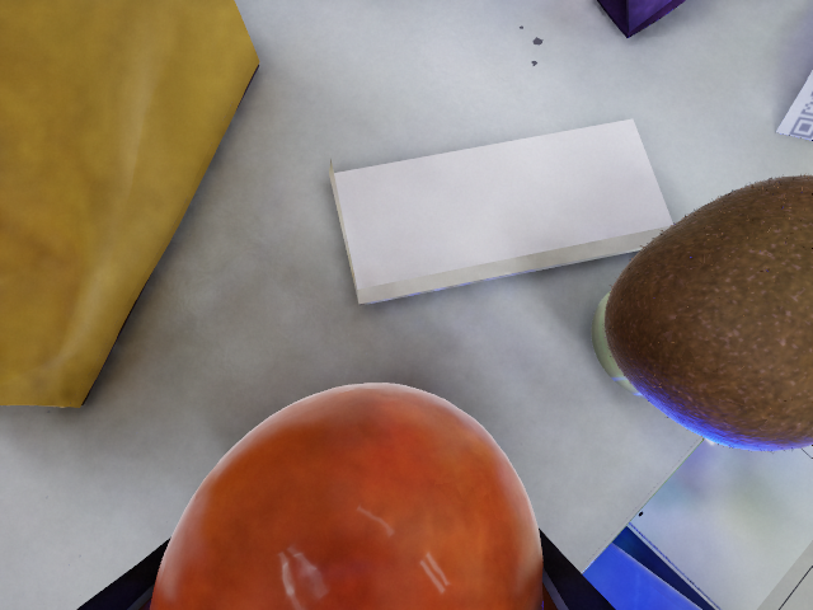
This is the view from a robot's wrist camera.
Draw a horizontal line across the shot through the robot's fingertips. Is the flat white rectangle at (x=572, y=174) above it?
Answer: Yes.
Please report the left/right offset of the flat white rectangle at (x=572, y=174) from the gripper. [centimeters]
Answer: Right by 7 cm.
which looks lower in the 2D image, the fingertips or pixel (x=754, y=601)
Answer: Pixel (x=754, y=601).
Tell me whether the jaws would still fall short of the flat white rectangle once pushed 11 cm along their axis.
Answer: No.
